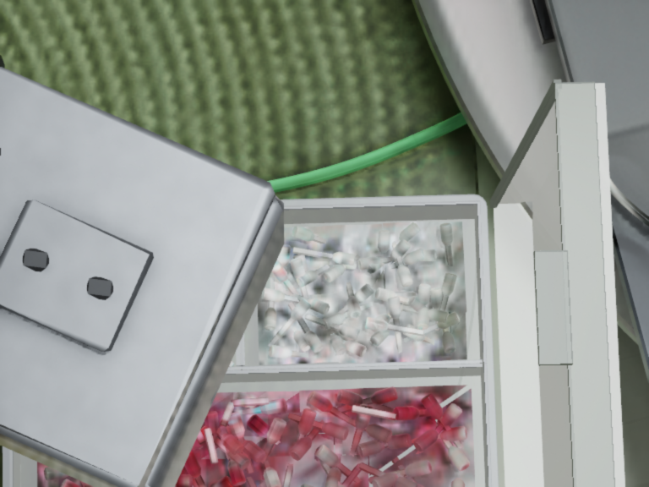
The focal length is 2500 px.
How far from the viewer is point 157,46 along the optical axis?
59.7cm

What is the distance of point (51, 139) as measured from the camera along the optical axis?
287mm

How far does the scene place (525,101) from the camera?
0.567 metres

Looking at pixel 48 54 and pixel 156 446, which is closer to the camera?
pixel 156 446

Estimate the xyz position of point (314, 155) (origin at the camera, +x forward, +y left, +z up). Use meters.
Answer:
(0.592, 0.002, 0.021)

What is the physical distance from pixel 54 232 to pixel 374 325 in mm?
290

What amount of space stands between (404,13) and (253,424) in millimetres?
107

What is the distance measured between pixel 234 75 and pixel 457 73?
0.191 feet

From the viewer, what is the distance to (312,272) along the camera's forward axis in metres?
0.574

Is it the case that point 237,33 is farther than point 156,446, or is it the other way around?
point 237,33

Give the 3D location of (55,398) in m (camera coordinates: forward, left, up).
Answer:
(0.282, 0.030, -0.018)

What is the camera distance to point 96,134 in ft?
0.943

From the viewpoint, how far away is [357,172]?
0.591 meters

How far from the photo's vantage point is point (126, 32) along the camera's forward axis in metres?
0.597

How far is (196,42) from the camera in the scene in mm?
597
